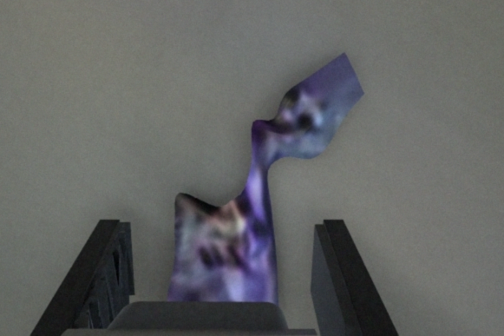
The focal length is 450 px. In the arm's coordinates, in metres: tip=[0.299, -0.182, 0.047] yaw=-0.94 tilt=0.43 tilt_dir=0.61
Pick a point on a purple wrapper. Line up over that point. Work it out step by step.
Purple wrapper: at (211, 238)
Spot straight below the gripper: (222, 252)
Gap right in the picture: about -0.004 m
Gap up in the picture: about 0.004 m
Picture right, in the arm's axes = (cos(yaw), sin(yaw)) = (cos(-0.94), sin(-0.94)) = (0.590, -0.808)
Picture up, in the arm's axes = (-sin(yaw), cos(yaw)) = (0.808, 0.590)
Move = gap right * picture right + gap up * picture up = -0.004 * (0.590, -0.808) + 0.004 * (0.808, 0.590) = (0.001, 0.006) m
Target = tip + move = (0.299, -0.182) + (0.001, 0.006) = (0.300, -0.176) m
Distance to move = sqrt(0.001^2 + 0.006^2) = 0.006 m
Already lined up (within 0.02 m)? 0.006 < 0.02, so yes
